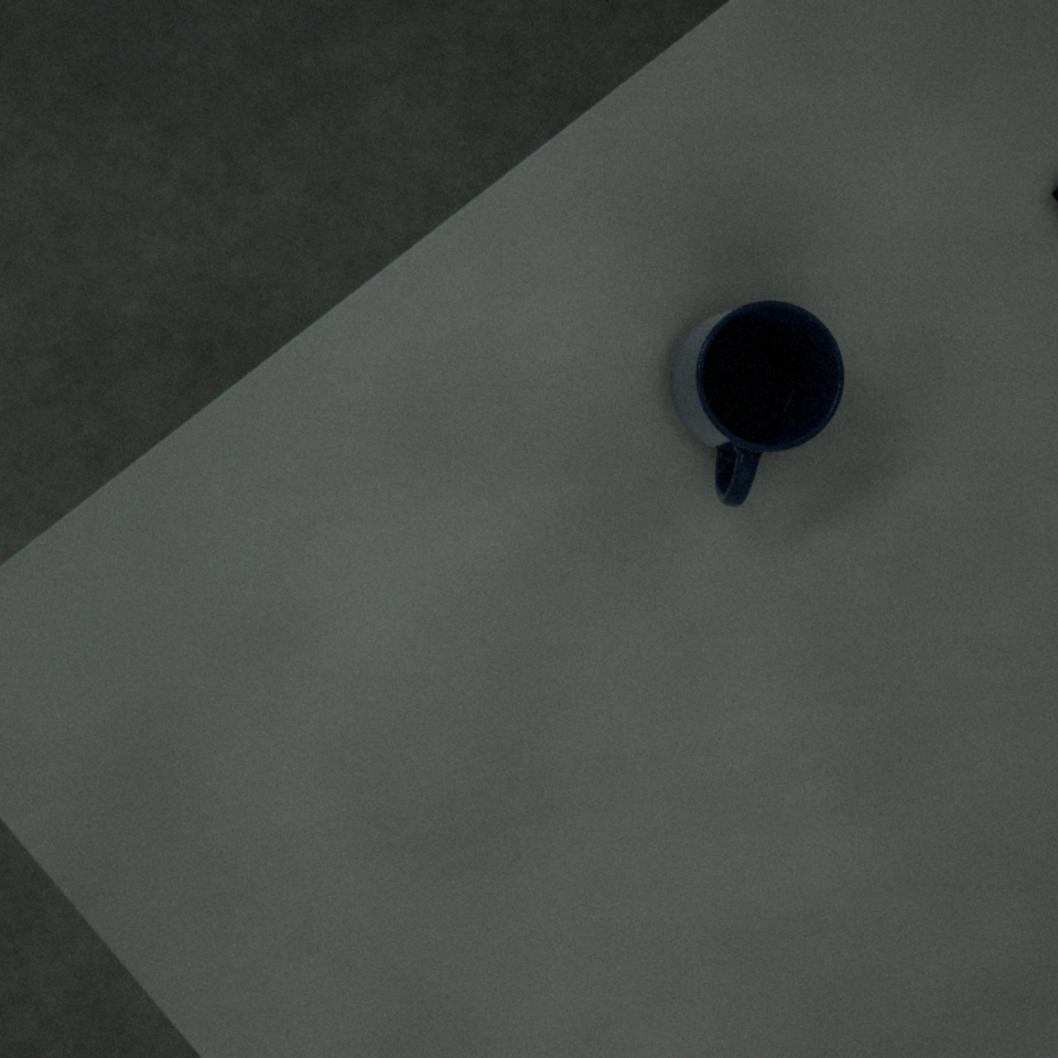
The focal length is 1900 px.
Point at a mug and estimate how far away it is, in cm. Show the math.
Pixel: (770, 371)
Opposite edges: (725, 313), (790, 448)
Span in pixels = √((790 − 725)² + (448 − 313)²) = 150 px
True span ≈ 7.9 cm
Distance from the camera = focal length × true span / span in pixels = 1900 × 7.9 / 150 = 100.1 cm
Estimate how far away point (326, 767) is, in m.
1.079
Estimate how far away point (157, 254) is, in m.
1.760
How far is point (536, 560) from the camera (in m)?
1.088
